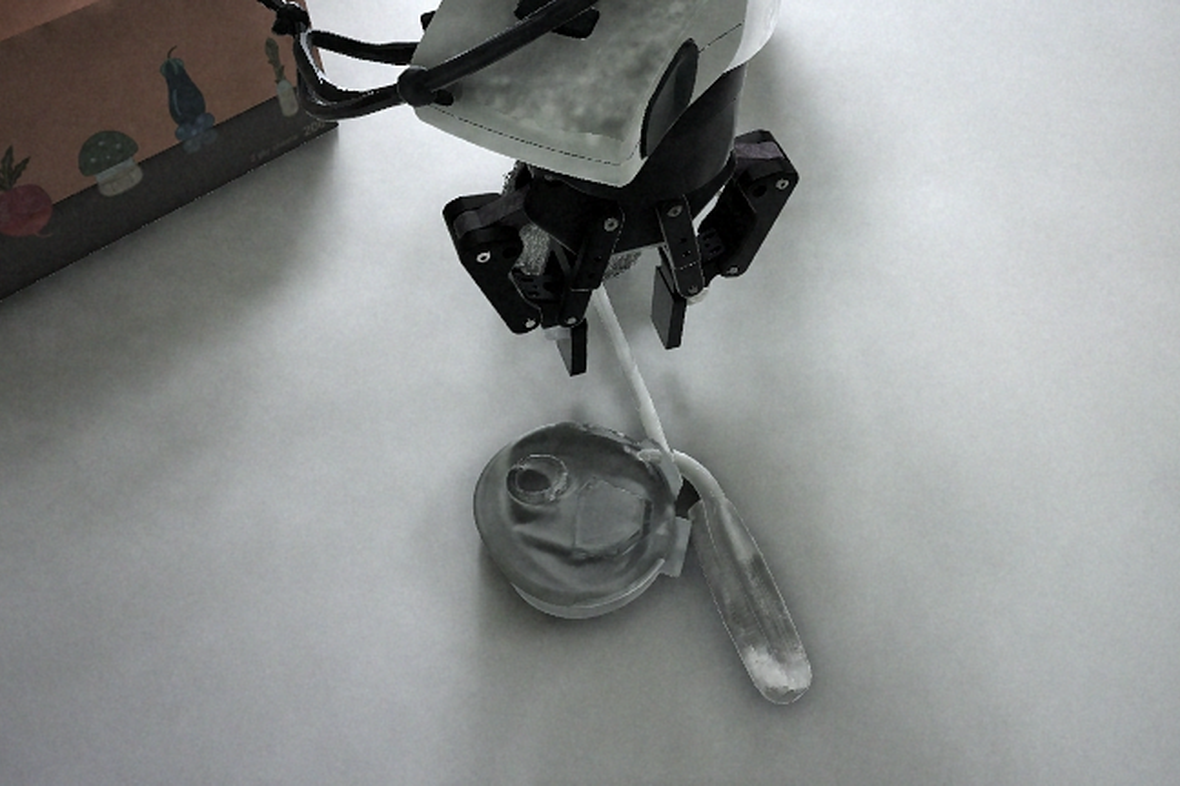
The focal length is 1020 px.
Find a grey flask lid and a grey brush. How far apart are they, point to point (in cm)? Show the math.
Grey flask lid: pixel (556, 550), depth ~ 41.8 cm
Grey brush: pixel (745, 604), depth ~ 40.0 cm
Difference across the image ~ 7.8 cm
Depth difference = 41.8 - 40.0 = 1.8 cm
Distance = sqrt(difference across the image**2 + depth difference**2) = sqrt(7.8**2 + 1.8**2) = 8.0 cm
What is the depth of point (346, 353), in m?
0.485
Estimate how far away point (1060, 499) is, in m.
0.459
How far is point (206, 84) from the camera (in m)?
0.498
